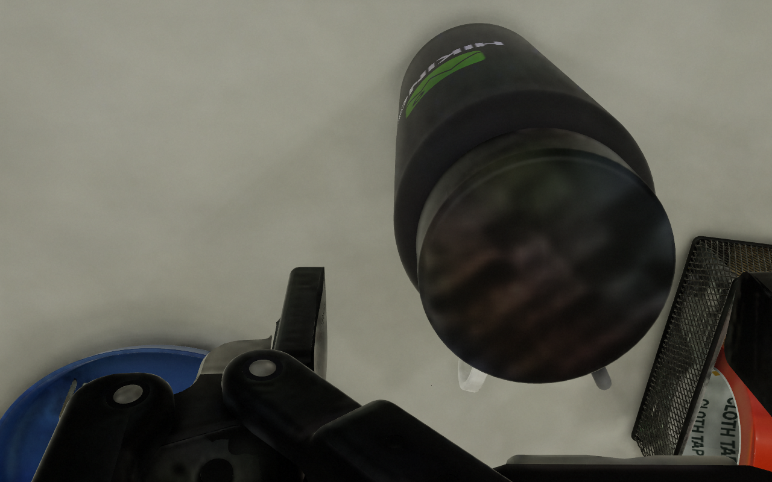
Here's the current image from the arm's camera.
Tell me how far the end effector's fingertips are from the black mesh holder at x=720, y=247.

roughly 312 millimetres

what in-plane offset gets the end effector aligned with the spot at pixel x=549, y=77 in the wrist cam view

23 millimetres right and 29 millimetres up

how far ahead of the gripper tips is the spot at pixel x=549, y=77 along its axis

roughly 90 millimetres

How far off is the spot at pixel x=682, y=297 from the hand's fingertips?

roughly 312 millimetres

